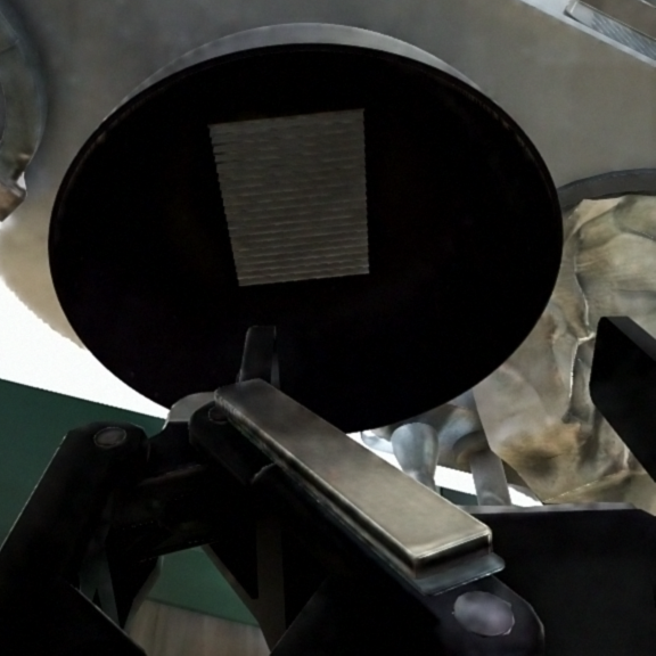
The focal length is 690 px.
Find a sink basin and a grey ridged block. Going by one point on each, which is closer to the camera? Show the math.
Sink basin: pixel (567, 194), depth ≈ 31.7 cm
Grey ridged block: pixel (264, 165), depth ≈ 26.2 cm
Comparison: 26.2 < 31.7
Closer: grey ridged block
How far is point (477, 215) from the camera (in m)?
0.270
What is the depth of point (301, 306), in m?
0.315
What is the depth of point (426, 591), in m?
0.065
